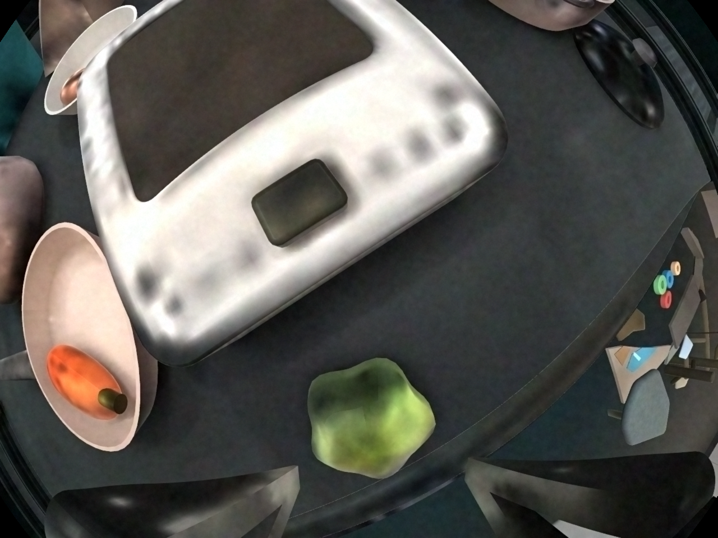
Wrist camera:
<question>What distance separates the orange carrot at column 96, row 384 from the camera? Give it in inches. Answer in a sentence.</question>
<answer>The camera is separated from the orange carrot at column 96, row 384 by 4.0 inches.</answer>
<question>At what distance from the camera does the long board at column 684, row 317 appear? Give it in inches. Answer in a sentence.</question>
<answer>The distance between the camera and the long board at column 684, row 317 comes out to 13.6 inches.</answer>
<question>Determine whether the black pot lid at column 643, row 105 or the white toy stove at column 229, row 213 is closer to the camera. Answer in a sentence.</question>
<answer>Comparing the black pot lid at column 643, row 105 and the white toy stove at column 229, row 213, the smaller distance from the camera belongs to the white toy stove.</answer>
<question>Please estimate how far the long board at column 684, row 317 lies from the orange carrot at column 96, row 384. Give it in inches. Answer in a sentence.</question>
<answer>The estimated distance from the orange carrot at column 96, row 384 to the long board at column 684, row 317 is 35.0 inches.</answer>
